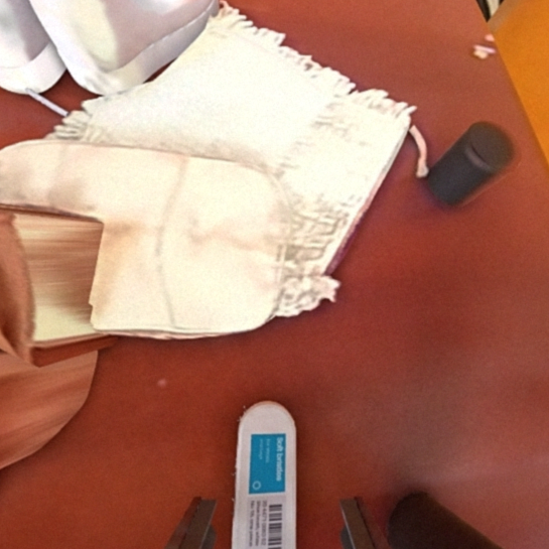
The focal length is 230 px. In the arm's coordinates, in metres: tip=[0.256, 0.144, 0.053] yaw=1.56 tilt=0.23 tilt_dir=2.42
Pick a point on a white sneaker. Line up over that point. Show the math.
White sneaker: at (111, 25)
Spot straight below the gripper: (276, 498)
Offset right in the picture ≈ -0.125 m
Offset up in the picture ≈ 0.315 m
Picture right, in the arm's axes = (cos(yaw), sin(yaw)) = (cos(1.56), sin(1.56)) = (0.011, 1.000)
Picture up, in the arm's axes = (-sin(yaw), cos(yaw)) = (-1.000, 0.011)
Move = offset right · picture right + offset up · picture up = -0.125 · (0.011, 1.000) + 0.315 · (-1.000, 0.011) = (-0.316, -0.122) m
Goal = tip + move = (0.256, 0.144) + (-0.316, -0.122) = (-0.060, 0.022) m
Length of the move = √((-0.316)² + (-0.122)²) = 0.339 m
Lined up to begin with (within 0.02 m)? 0.339 ≥ 0.02, so no
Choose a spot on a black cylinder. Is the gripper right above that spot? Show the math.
Black cylinder: at (481, 168)
Spot straight below the gripper: (276, 498)
Offset right in the picture ≈ 0.168 m
Offset up in the picture ≈ 0.235 m
Picture right, in the arm's axes = (cos(yaw), sin(yaw)) = (cos(1.56), sin(1.56)) = (0.011, 1.000)
Picture up, in the arm's axes = (-sin(yaw), cos(yaw)) = (-1.000, 0.011)
Move = offset right · picture right + offset up · picture up = 0.168 · (0.011, 1.000) + 0.235 · (-1.000, 0.011) = (-0.233, 0.171) m
Goal = tip + move = (0.256, 0.144) + (-0.233, 0.171) = (0.023, 0.315) m
Length of the move = √((-0.233)² + 0.171²) = 0.289 m
Lined up (within 0.02 m)? 0.289 ≥ 0.02, so no
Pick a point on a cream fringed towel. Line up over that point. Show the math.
Cream fringed towel: at (274, 104)
Spot straight below the gripper: (276, 498)
Offset right in the picture ≈ -0.004 m
Offset up in the picture ≈ 0.289 m
Picture right, in the arm's axes = (cos(yaw), sin(yaw)) = (cos(1.56), sin(1.56)) = (0.011, 1.000)
Picture up, in the arm's axes = (-sin(yaw), cos(yaw)) = (-1.000, 0.011)
Move = offset right · picture right + offset up · picture up = -0.004 · (0.011, 1.000) + 0.289 · (-1.000, 0.011) = (-0.289, -0.001) m
Goal = tip + move = (0.256, 0.144) + (-0.289, -0.001) = (-0.033, 0.143) m
Length of the move = √((-0.289)² + (-0.001)²) = 0.289 m
Lined up to begin with (within 0.02 m)? 0.289 ≥ 0.02, so no
